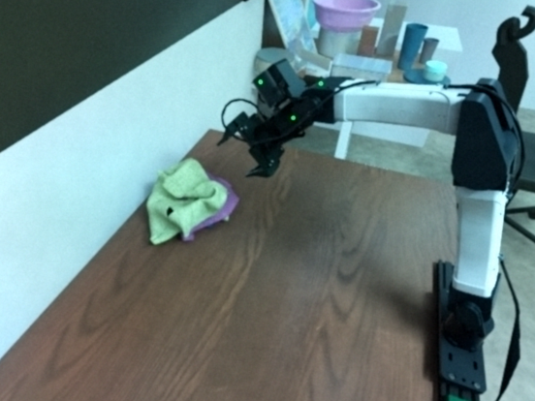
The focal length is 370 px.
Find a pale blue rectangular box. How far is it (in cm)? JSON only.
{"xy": [348, 61], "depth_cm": 164.2}
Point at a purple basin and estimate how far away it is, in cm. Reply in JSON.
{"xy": [347, 8], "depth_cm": 195.6}
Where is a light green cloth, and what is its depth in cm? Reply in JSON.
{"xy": [199, 202], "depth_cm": 85.5}
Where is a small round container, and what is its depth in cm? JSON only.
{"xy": [432, 74], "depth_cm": 145.9}
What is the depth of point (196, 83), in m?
1.128
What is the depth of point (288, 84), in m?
0.636
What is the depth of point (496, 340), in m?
1.530
